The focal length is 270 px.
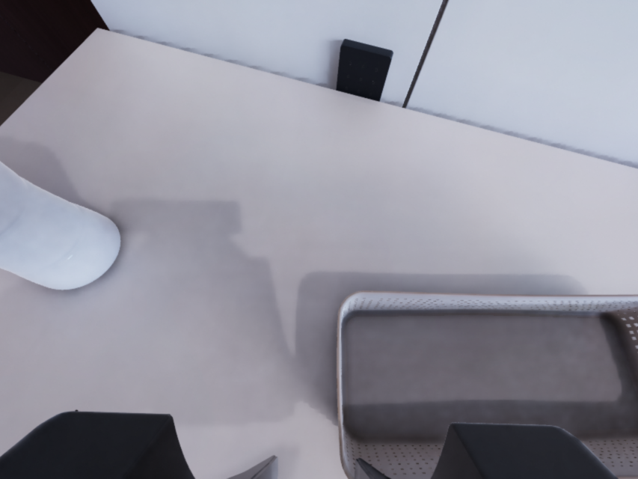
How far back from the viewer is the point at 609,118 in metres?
0.256

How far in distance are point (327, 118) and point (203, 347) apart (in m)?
0.249

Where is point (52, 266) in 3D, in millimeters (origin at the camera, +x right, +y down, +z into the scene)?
(-181, 19, 188)

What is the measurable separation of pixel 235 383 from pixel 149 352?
0.068m

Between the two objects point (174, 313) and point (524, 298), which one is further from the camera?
point (174, 313)

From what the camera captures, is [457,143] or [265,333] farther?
[457,143]

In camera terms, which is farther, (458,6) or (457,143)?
(457,143)

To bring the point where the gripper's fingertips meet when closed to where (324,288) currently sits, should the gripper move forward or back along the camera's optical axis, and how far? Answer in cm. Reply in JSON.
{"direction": "forward", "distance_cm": 9.5}

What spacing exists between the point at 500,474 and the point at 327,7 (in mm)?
324

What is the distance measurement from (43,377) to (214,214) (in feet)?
0.537

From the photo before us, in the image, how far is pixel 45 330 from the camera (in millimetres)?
207

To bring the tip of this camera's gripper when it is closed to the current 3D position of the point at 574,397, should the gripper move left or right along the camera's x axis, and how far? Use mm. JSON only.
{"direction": "right", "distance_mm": 192}

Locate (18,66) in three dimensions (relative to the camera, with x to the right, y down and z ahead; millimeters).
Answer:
(-1341, -774, 1242)

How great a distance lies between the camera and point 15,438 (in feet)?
0.598

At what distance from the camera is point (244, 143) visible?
27.6 cm

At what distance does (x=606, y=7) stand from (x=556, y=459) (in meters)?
0.309

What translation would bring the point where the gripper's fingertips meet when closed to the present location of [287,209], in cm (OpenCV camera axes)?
(-2.8, -13.5, 12.1)

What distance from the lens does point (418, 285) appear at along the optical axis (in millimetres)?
226

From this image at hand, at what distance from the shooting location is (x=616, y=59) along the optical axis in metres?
0.215

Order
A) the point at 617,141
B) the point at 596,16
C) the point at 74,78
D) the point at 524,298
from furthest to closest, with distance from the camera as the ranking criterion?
the point at 74,78, the point at 617,141, the point at 596,16, the point at 524,298

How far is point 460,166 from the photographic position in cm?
27.3

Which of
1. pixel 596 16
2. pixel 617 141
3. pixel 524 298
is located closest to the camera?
pixel 524 298

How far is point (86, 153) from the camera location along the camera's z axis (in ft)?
0.870

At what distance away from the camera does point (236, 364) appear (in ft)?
0.660

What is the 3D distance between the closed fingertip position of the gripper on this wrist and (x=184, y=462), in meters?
0.107

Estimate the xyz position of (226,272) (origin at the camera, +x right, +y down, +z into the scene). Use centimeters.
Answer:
(-7.7, 2.7, 22.6)

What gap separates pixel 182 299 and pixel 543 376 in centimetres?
28.6
